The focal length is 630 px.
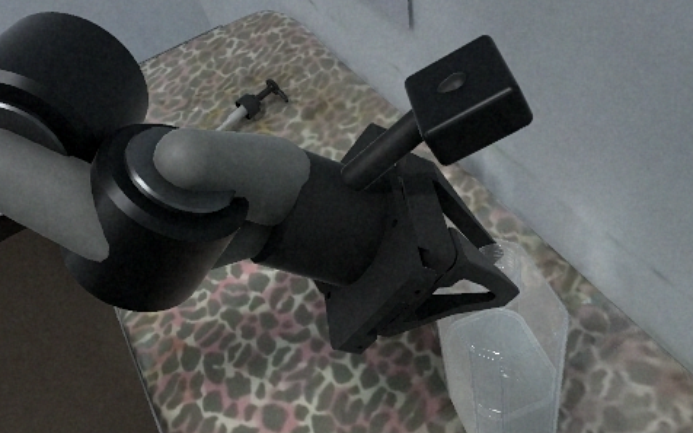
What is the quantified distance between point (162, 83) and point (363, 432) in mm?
605

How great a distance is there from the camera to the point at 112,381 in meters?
1.43

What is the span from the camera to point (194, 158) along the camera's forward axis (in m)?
0.21

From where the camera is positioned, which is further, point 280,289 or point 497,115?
point 280,289

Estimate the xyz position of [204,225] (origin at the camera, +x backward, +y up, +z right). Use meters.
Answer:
(-0.219, -0.003, -0.049)

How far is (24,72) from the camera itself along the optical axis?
21.0cm

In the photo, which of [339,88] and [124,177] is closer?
[124,177]

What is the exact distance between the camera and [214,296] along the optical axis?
25.33 inches

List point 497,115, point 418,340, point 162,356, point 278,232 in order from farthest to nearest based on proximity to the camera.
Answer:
1. point 162,356
2. point 418,340
3. point 278,232
4. point 497,115

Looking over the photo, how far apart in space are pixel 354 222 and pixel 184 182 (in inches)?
3.36

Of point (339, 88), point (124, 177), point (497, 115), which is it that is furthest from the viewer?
point (339, 88)

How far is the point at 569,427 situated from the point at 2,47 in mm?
459

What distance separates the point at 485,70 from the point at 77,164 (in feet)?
0.51

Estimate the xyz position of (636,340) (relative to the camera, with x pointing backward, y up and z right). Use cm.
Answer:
(-52.5, -10.3, 24.2)

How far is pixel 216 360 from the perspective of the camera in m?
0.59

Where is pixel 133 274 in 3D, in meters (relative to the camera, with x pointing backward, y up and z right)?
(-0.223, -0.020, -0.075)

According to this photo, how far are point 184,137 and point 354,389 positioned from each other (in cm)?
38.2

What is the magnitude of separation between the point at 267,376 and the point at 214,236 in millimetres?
379

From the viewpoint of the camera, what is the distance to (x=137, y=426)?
133.7 cm

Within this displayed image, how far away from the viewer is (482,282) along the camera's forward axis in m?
0.31

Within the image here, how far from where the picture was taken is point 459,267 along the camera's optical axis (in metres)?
0.28

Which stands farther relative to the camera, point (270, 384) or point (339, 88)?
point (339, 88)

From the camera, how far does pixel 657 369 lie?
1.664 ft
